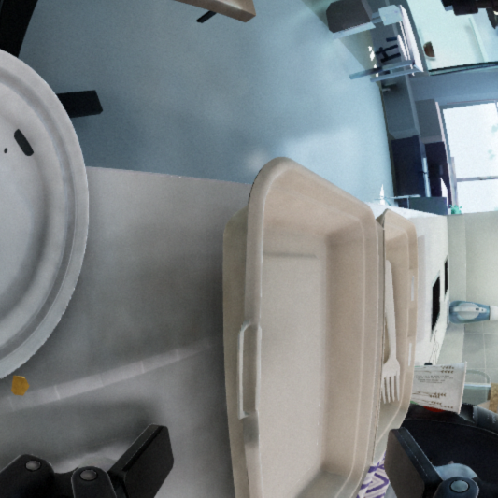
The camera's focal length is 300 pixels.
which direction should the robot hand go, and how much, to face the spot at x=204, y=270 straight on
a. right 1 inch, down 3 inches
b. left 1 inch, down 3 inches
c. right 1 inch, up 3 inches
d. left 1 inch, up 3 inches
d.
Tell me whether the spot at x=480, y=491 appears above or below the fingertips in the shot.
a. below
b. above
a.
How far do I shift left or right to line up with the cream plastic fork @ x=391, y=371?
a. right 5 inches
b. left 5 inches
a.
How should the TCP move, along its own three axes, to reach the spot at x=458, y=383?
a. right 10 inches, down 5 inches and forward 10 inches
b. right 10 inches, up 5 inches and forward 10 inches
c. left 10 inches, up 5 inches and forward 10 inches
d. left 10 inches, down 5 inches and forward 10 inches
a.
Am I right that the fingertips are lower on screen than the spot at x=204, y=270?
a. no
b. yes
b.
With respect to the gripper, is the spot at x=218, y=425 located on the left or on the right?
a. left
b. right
a.
